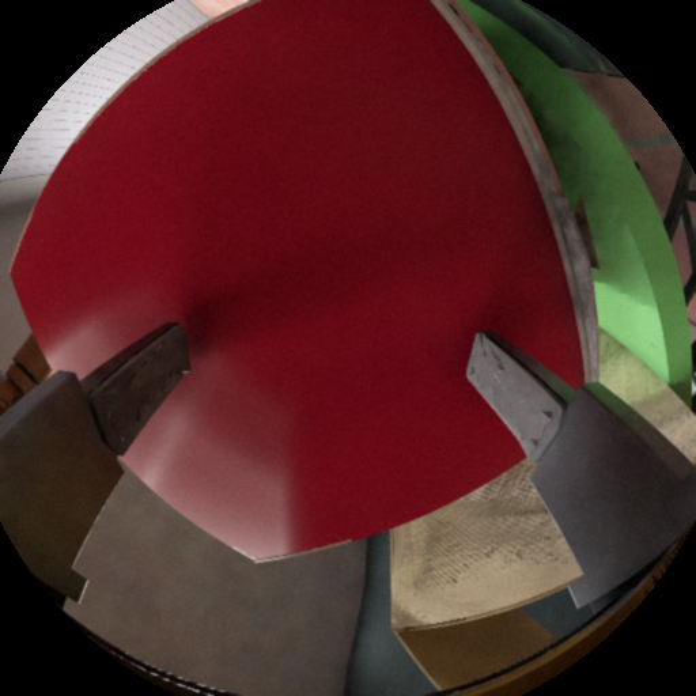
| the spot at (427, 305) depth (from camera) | 8 centimeters |
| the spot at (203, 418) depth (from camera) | 9 centimeters |
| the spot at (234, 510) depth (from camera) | 11 centimeters |
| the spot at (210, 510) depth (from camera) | 11 centimeters |
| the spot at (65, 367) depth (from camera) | 7 centimeters |
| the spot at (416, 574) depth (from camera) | 18 centimeters |
